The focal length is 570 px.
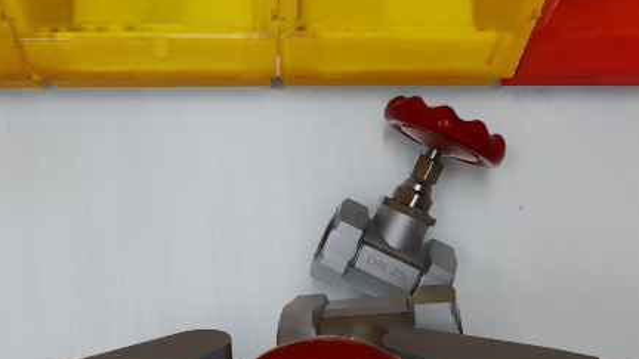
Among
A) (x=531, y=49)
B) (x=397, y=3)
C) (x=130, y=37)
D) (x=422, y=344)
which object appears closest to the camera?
(x=422, y=344)

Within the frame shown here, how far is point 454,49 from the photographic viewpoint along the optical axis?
0.281 metres

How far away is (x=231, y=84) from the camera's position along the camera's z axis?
306 mm

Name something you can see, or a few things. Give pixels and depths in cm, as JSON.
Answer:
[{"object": "silver gate valve", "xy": [400, 226], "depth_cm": 27.2}]

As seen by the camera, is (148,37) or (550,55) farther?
(550,55)

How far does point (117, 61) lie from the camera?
0.271 metres

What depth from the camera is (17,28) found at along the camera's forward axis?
0.833 feet

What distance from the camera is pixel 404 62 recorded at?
286 millimetres

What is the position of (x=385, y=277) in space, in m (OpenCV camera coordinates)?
(0.031, 0.046, 0.267)

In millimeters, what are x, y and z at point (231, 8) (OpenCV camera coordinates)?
(-48, -94, 308)

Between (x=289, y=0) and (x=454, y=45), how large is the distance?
8.4 cm

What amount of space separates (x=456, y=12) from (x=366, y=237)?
14.1cm

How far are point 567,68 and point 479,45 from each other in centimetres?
5.2

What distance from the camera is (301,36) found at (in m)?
0.270

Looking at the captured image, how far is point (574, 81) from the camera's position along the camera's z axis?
319mm

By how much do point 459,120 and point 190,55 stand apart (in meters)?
0.130

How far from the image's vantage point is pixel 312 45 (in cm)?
27.2

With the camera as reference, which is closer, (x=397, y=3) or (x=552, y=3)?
(x=552, y=3)
